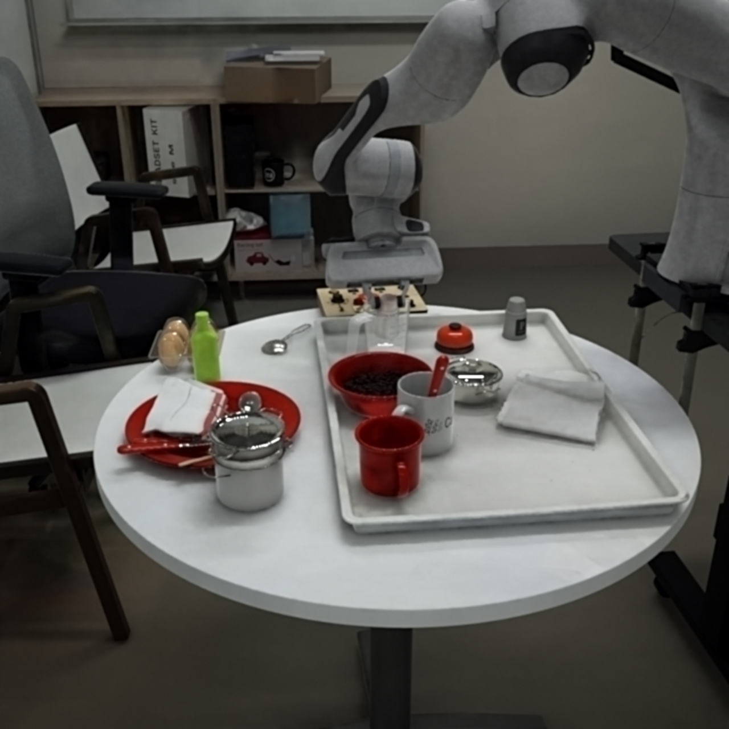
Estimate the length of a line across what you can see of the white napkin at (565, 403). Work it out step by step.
True size ≈ 14.2 cm
Opposite edges: (509, 392), (601, 410)
Apparent size = sqrt((601 - 509)^2 + (410 - 392)^2) = 94 px
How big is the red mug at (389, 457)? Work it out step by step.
True size ≈ 11.3 cm
Opposite edges: (389, 415), (389, 497)
Apparent size = 497 - 415 = 82 px
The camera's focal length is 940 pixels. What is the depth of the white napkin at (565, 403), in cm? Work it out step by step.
Depth = focal length * true size / apparent size = 940 * 14.2 / 94 = 142.0 cm
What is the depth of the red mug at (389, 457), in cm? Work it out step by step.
Depth = focal length * true size / apparent size = 940 * 11.3 / 82 = 129.5 cm
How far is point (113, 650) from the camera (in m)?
2.026
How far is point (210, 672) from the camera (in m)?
1.965
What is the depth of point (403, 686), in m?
1.662
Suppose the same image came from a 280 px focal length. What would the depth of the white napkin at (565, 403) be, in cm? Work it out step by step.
Depth = focal length * true size / apparent size = 280 * 14.2 / 94 = 42.3 cm
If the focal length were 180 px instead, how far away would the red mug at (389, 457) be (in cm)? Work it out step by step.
Depth = focal length * true size / apparent size = 180 * 11.3 / 82 = 24.8 cm
